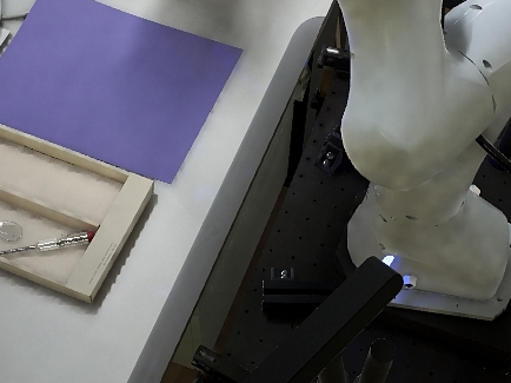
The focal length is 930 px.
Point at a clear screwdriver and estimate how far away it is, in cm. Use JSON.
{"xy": [72, 240], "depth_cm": 120.2}
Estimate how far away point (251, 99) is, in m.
1.372
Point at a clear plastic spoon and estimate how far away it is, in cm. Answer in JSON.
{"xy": [11, 232], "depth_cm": 121.4}
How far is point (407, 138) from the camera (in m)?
0.820
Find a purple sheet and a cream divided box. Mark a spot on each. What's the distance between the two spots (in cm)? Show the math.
Purple sheet: pixel (110, 57), depth ≈ 139.0 cm
Cream divided box: pixel (71, 197), depth ≈ 125.4 cm
Difference in the image plane ≈ 20.4 cm
Depth difference = 139.0 − 125.4 = 13.6 cm
Total distance = √(difference in the image plane² + depth difference²) = √(20.4² + 13.6²) = 24.5 cm
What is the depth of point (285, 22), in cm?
146.0
